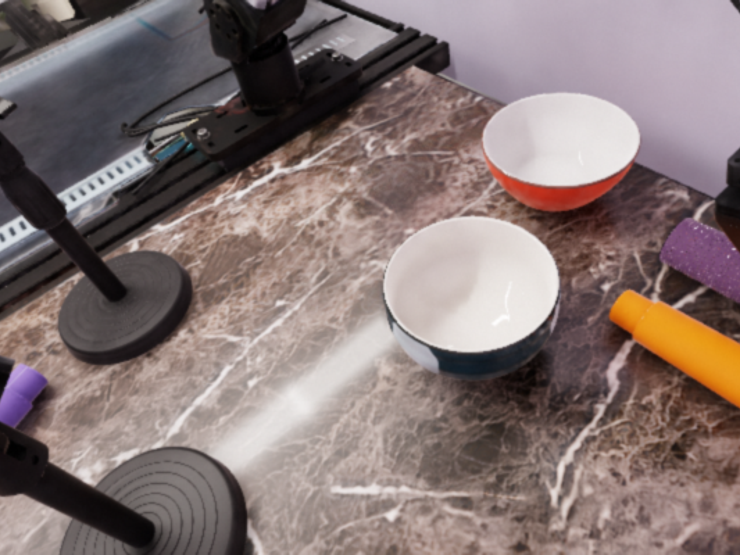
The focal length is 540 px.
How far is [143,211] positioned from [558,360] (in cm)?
41.5

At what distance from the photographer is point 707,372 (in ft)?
1.043

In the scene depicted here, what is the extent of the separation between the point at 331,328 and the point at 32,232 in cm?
34.6

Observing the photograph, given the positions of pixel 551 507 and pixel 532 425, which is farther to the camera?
pixel 532 425

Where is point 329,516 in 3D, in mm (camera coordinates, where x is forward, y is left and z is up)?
(327, 24, -145)

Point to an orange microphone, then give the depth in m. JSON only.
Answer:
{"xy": [730, 380], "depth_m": 0.309}

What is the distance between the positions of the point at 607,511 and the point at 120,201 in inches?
20.16

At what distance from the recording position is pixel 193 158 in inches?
23.04

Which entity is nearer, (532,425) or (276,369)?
(532,425)

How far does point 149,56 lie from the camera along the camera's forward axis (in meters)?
0.754

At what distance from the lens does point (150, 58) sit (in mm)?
748

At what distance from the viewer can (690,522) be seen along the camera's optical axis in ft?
0.960

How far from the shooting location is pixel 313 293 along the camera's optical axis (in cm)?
44.0

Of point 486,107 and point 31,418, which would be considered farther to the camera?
point 486,107

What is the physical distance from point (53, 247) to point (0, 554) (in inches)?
11.23

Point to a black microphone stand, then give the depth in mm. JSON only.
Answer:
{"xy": [93, 311], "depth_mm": 442}

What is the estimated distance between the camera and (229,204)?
1.733ft

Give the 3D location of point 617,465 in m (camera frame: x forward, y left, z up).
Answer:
(0.317, -0.146, -0.111)

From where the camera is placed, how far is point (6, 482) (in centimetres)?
22.2
